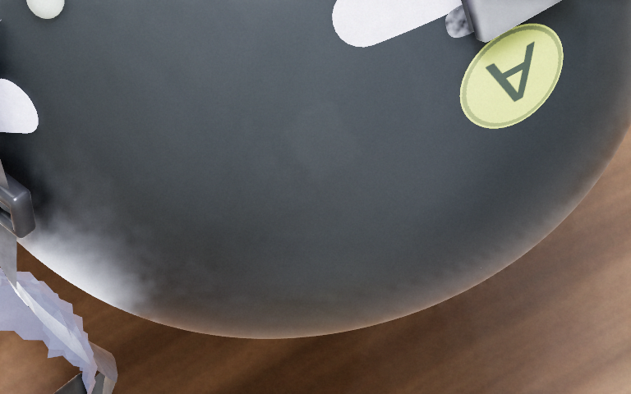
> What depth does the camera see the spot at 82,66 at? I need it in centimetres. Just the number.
54.8
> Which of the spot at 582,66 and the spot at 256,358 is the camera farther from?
spot at 256,358
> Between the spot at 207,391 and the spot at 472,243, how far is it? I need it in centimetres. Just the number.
17.9
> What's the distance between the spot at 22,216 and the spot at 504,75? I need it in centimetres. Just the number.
12.5
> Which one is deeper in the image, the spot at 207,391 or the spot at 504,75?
spot at 207,391
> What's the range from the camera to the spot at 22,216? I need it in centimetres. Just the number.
58.6
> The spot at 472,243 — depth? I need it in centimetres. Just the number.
58.5
